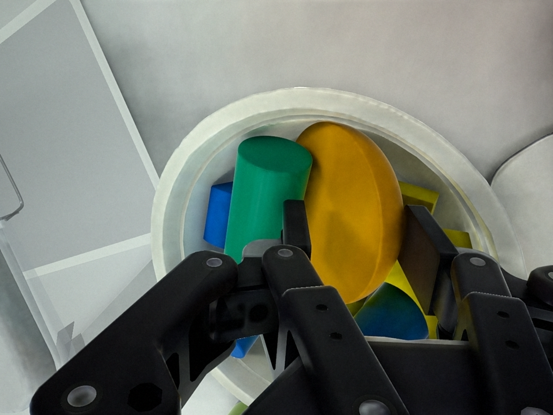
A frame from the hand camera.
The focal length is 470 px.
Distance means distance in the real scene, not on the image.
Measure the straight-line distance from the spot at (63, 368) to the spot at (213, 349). Best guess: 4.6 centimeters.
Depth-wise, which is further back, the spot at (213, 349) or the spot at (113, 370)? The spot at (213, 349), it's more distant.
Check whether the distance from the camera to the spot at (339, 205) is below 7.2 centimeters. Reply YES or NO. NO
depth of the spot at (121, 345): Estimated at 9.0 centimeters.
